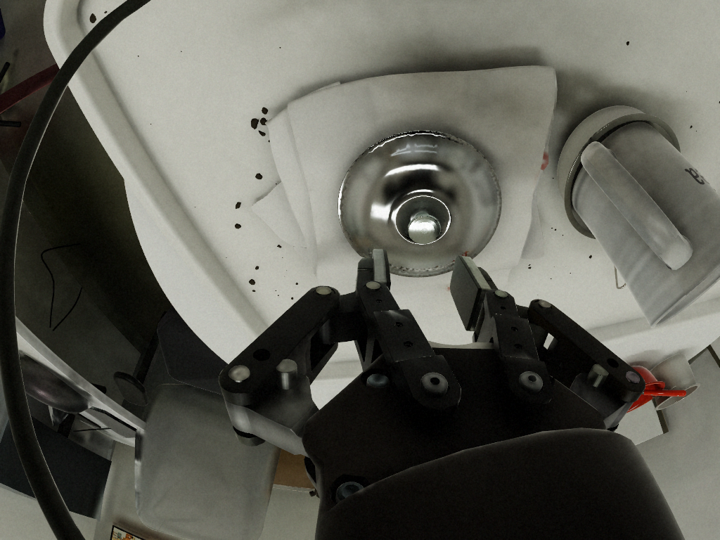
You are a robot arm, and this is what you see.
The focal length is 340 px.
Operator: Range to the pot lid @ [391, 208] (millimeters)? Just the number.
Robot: 178
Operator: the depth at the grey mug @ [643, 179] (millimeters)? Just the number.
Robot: 124
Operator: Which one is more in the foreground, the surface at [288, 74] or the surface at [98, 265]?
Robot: surface at [288, 74]
